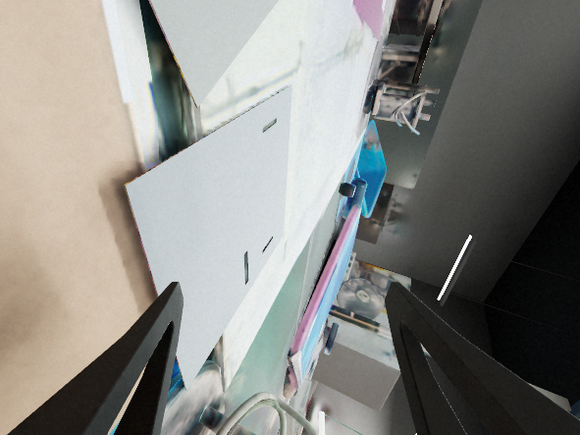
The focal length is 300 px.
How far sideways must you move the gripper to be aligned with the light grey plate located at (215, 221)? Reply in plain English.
Probably 4.4 cm to the left.

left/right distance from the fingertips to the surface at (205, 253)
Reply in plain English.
I'd say 5.1 cm to the left.

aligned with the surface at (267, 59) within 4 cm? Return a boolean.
False

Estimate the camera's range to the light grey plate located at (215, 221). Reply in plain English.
Roughly 21.3 cm.

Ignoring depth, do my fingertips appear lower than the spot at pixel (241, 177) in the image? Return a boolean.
True.

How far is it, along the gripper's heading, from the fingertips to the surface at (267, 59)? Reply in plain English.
17.2 cm more.

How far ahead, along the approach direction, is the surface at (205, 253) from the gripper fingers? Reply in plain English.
6.7 cm more.

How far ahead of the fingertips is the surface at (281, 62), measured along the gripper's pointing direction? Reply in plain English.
The surface at (281, 62) is 19.9 cm ahead.

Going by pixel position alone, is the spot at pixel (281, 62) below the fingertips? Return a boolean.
False.

